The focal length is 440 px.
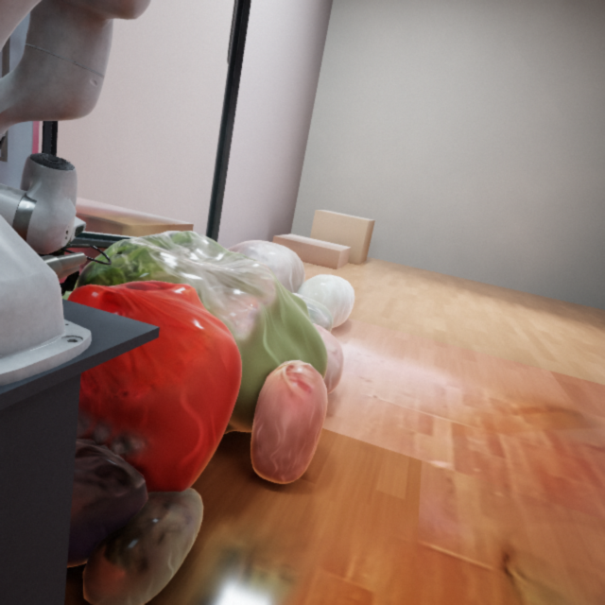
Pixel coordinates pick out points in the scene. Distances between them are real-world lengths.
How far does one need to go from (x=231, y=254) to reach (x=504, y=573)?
87.8 cm

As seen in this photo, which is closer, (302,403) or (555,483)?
(302,403)

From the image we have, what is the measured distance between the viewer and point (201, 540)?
0.758 metres

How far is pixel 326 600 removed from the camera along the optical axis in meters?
0.690

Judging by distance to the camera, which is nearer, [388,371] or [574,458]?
[574,458]

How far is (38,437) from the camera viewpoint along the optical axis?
0.408 meters

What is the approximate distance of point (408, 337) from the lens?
2215 mm

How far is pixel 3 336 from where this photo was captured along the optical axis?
31.8cm

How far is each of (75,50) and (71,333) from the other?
1.574 ft

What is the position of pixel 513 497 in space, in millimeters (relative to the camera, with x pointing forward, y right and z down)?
(1053, 505, 467)

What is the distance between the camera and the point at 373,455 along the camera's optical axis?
43.98 inches

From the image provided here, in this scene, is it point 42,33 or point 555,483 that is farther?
point 555,483

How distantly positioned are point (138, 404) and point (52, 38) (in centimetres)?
54.0

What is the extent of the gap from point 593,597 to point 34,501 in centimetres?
93.5

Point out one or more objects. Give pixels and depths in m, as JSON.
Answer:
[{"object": "small pink bag", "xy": [296, 397], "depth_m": 0.853}, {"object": "grey-brown bag", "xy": [112, 564], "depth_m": 0.592}]

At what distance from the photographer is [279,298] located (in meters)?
1.054

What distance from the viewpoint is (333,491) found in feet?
3.118

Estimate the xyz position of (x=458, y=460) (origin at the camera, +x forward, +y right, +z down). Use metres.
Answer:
(1.168, 0.415, 0.420)
